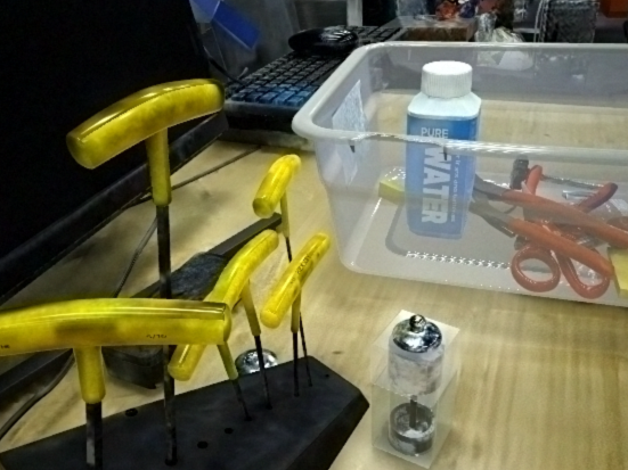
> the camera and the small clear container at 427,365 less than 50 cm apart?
Yes.
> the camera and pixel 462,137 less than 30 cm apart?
No.
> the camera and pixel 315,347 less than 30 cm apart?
No.
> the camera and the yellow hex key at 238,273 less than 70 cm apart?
Yes.
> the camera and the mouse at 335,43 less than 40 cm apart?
No.
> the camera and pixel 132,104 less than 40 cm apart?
Yes.
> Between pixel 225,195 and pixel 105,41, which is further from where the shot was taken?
pixel 225,195
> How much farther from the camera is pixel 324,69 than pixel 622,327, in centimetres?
39.2
